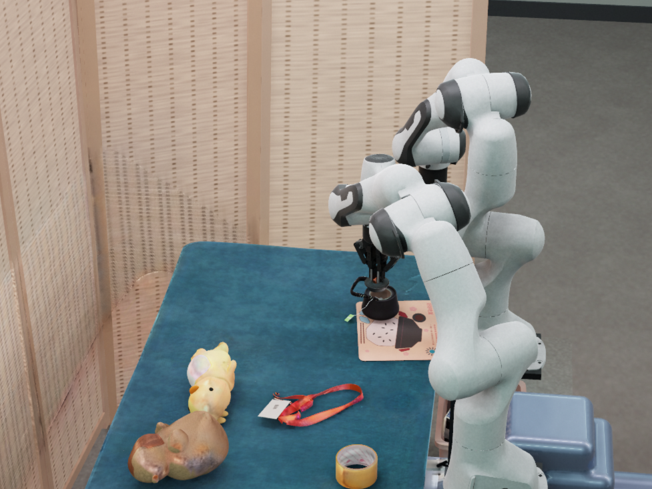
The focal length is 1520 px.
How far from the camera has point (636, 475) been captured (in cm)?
384.7

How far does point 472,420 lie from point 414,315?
75.1cm

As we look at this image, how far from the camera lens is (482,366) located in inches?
120.07

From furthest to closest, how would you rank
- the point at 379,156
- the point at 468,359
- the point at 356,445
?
the point at 379,156 → the point at 356,445 → the point at 468,359

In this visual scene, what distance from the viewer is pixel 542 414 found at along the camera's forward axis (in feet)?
11.39

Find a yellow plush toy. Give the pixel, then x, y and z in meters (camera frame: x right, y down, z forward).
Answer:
[215,395], at (-0.249, 0.341, 3.449)

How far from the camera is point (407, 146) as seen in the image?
3.73 metres

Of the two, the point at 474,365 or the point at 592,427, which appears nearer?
the point at 474,365

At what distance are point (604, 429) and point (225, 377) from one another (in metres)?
0.89

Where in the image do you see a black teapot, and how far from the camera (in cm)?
(375,310), 382.0 cm

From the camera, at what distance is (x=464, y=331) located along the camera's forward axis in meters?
3.06

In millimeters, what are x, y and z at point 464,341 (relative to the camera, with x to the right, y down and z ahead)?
(278, 195, 3050)

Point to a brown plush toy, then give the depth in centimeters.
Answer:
[179,443], 324.0 centimeters

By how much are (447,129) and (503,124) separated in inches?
16.74

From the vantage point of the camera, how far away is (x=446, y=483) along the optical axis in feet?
10.74

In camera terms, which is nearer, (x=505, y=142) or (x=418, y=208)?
(x=418, y=208)

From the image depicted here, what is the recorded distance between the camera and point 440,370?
9.972 ft

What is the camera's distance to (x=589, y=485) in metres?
3.40

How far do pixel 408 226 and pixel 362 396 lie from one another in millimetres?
585

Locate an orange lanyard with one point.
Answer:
(275, 406)

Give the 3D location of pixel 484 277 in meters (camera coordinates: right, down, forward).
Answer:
(0.369, 0.078, 3.556)
